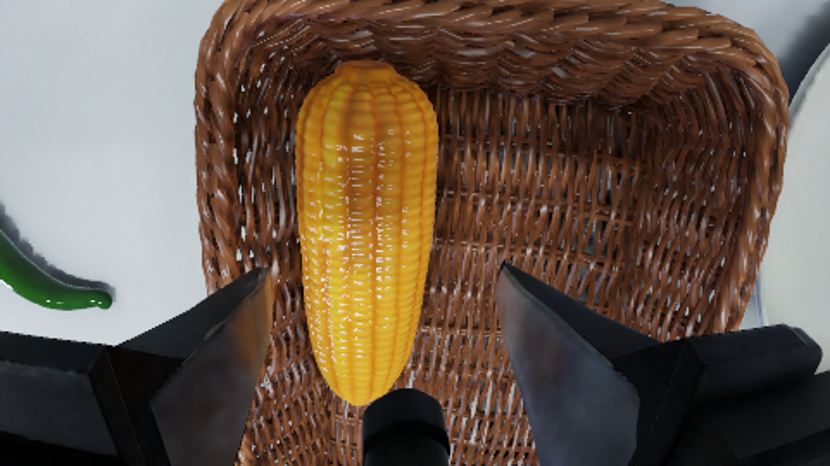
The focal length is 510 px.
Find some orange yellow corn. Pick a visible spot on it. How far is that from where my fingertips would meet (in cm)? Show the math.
Where the fingertips would meet: pixel (387, 286), depth ≈ 13.1 cm
Orange yellow corn: pixel (389, 132), depth ≈ 14.9 cm
Ahead = object depth - fingertip depth = 14.9 - 13.1 = 1.8 cm
Right of the fingertips ≈ 0.2 cm
Down from the fingertips ≈ -4.2 cm
Distance = √(ahead² + right² + down²) = √(1.8² + 0.2² + (-4.2)²) = 4.6 cm
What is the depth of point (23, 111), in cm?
25.5
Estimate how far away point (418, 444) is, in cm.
4.4
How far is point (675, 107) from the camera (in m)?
0.154
